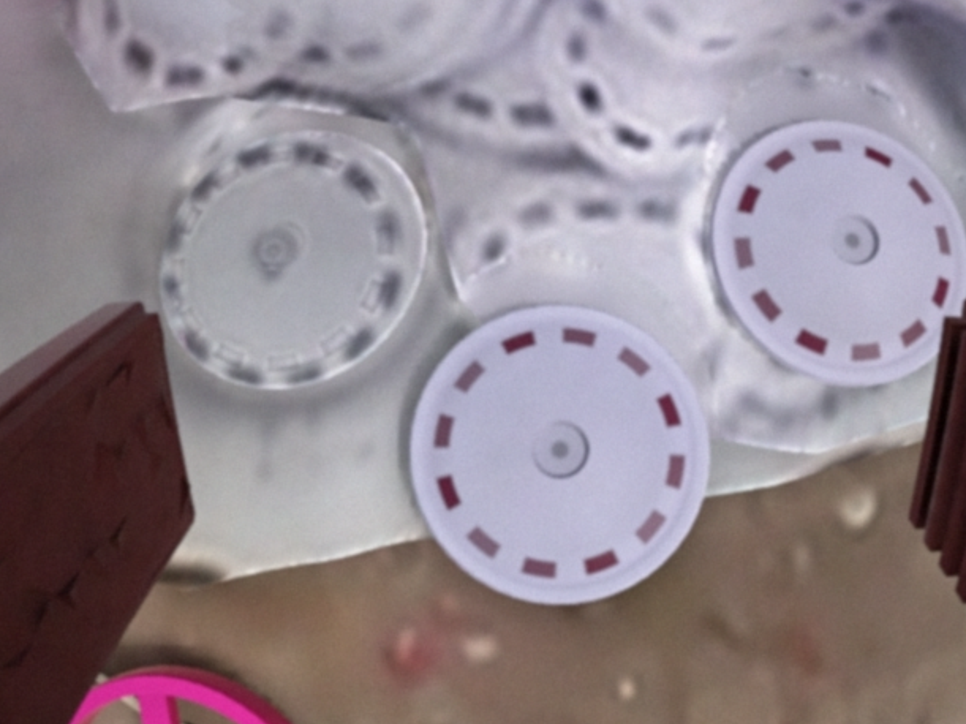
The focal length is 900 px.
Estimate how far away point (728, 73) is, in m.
0.16
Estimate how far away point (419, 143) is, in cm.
16.3
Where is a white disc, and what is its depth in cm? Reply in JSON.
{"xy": [568, 443], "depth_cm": 15.2}
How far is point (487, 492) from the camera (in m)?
0.15
